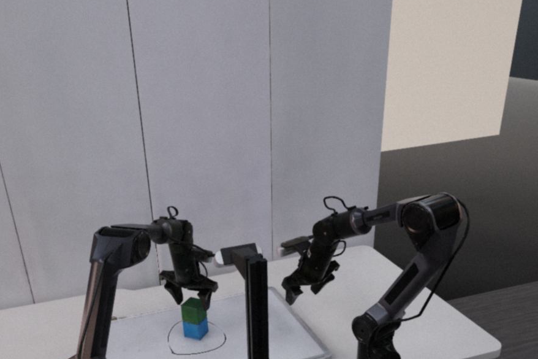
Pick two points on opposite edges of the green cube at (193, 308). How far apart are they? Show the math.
Real span ≈ 6.9 cm
Opposite edges: (190, 323), (196, 298)
Span in pixels = sqrt((196 - 190)^2 + (323 - 298)^2) = 26 px
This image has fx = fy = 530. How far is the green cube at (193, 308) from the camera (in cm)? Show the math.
Depth = focal length * real span / span in pixels = 530 * 6.9 / 26 = 140.7 cm
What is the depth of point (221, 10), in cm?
151.4
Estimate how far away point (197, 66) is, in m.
1.56
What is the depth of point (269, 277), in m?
1.79
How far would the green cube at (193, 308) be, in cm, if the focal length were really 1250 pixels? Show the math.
Depth = focal length * real span / span in pixels = 1250 * 6.9 / 26 = 331.7 cm
